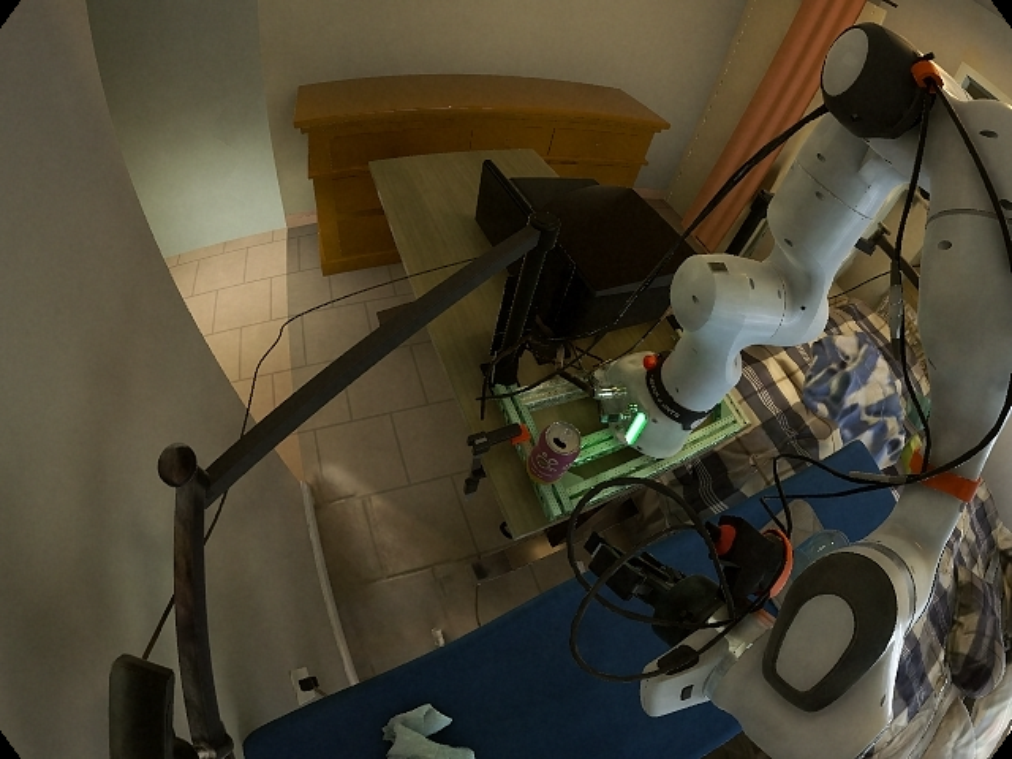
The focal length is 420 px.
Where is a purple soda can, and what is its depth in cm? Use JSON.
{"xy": [560, 456], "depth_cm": 57.8}
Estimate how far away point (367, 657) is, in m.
1.110
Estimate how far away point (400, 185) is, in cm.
115.0
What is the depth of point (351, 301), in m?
1.910
